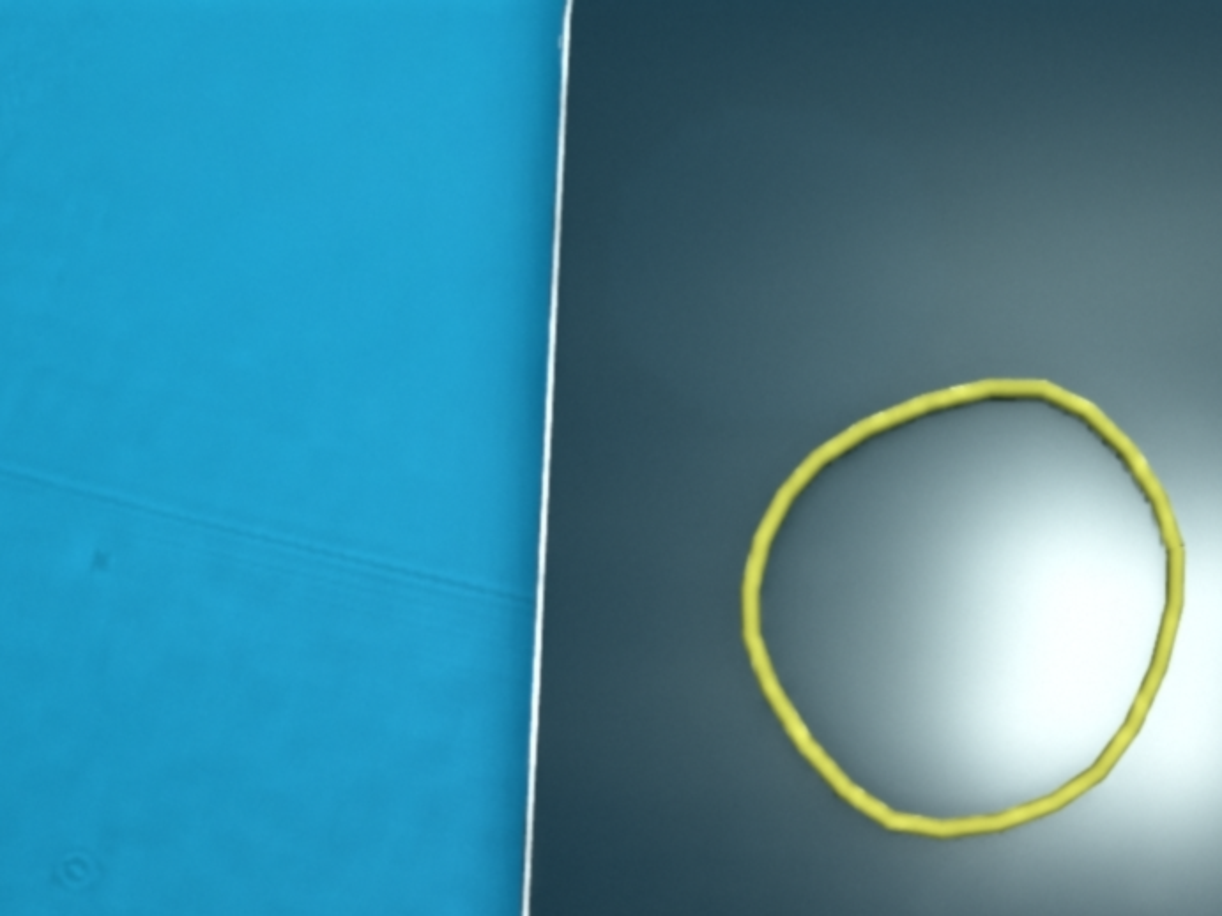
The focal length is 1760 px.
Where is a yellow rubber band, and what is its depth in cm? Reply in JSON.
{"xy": [794, 487], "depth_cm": 17.9}
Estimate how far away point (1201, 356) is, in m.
0.181
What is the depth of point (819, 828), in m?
0.175
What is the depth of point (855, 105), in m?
0.188
